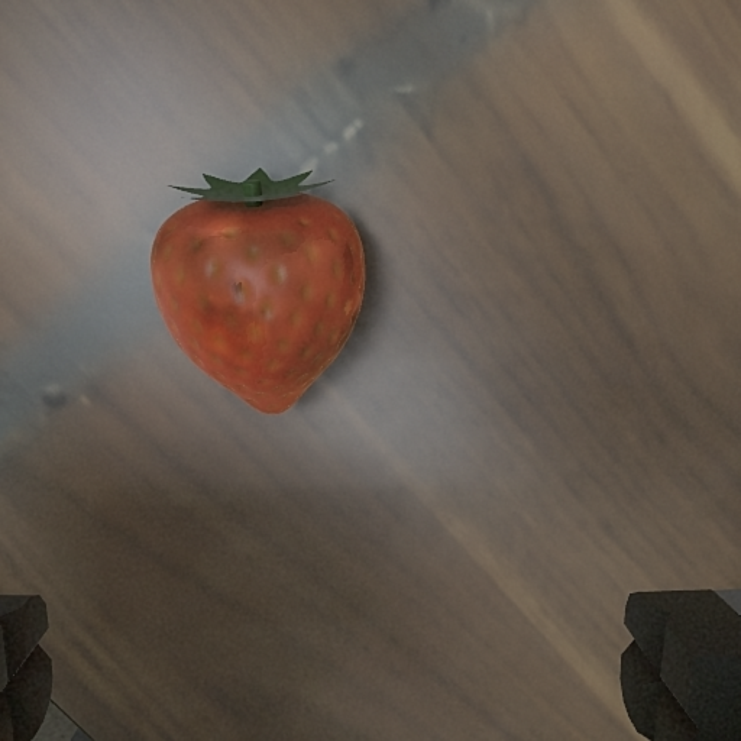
The arm's lateral step to align the jaws with pixel (666, 434) is 8 cm to the right.
The TCP reaches pixel (455, 400) after a tool-frame translation of 3 cm to the right, 1 cm up and 8 cm forward.
For alignment with pixel (167, 546), the direction of travel is left.
Pixel (666, 434) lies at roughly 17 cm from the camera.
For the fingertips to be even with pixel (167, 546), the arm must advance 8 cm.
